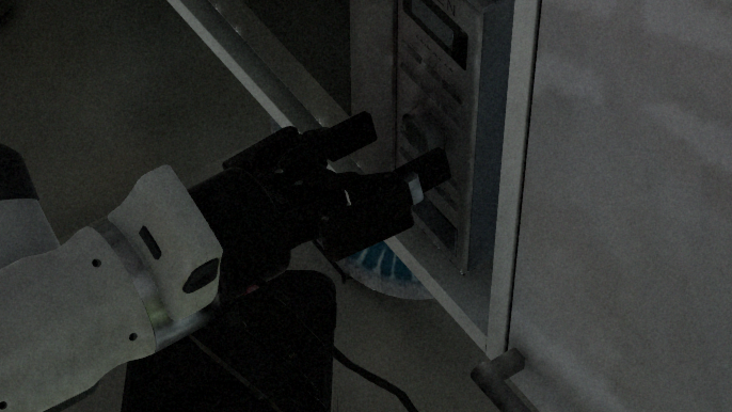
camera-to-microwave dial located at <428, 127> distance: 44 in
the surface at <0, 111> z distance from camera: 81 in
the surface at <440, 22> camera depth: 42 in
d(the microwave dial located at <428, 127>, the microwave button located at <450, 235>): 4 in
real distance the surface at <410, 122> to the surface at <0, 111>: 41 in
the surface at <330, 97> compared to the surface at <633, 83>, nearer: the surface at <633, 83>
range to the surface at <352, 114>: 49 in
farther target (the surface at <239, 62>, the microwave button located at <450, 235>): the surface at <239, 62>
